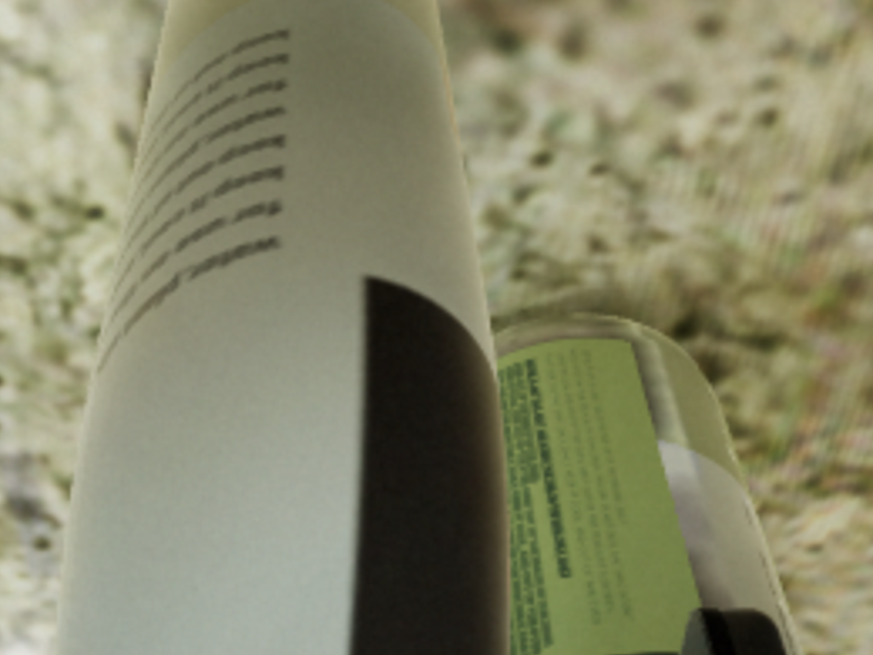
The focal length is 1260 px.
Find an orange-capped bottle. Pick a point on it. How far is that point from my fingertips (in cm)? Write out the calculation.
Where the fingertips would meet: at (295, 619), depth ≈ 11.4 cm
Orange-capped bottle: at (344, 512), depth ≈ 9.4 cm
Ahead = object depth - fingertip depth = 9.4 - 11.4 = -2.0 cm
Right of the fingertips ≈ 0.5 cm
Down from the fingertips ≈ -1.1 cm
Total distance = √(ahead² + right² + down²) = √((-2.0)² + 0.5² + (-1.1)²) = 2.3 cm
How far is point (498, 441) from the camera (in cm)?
11.2
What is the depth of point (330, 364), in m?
0.102
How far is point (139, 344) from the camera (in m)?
0.114
